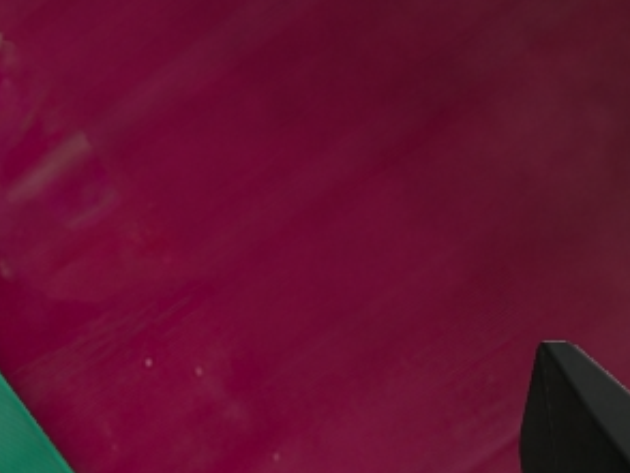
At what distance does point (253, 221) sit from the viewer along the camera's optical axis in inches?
13.58

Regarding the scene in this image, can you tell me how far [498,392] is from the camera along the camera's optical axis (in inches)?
14.20

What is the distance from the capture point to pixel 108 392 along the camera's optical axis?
350 millimetres

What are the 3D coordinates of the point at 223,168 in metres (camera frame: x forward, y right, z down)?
(0.341, -0.022, -0.017)

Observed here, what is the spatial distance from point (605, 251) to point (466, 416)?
54 mm

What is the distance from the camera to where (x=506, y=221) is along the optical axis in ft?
1.154

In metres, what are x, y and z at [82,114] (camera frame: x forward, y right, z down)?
(0.335, -0.056, -0.029)

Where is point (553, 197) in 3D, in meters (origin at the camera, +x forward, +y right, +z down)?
(0.352, 0.058, -0.009)

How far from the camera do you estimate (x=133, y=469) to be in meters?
0.355

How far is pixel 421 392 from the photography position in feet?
1.176

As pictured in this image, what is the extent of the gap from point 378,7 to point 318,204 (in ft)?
0.163

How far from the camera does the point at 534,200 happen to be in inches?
13.83

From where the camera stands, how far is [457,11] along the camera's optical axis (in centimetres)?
34.0

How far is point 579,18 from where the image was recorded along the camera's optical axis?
0.343 metres

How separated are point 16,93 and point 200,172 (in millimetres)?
48

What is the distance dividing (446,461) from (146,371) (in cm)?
8.0

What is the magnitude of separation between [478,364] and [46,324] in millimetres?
109
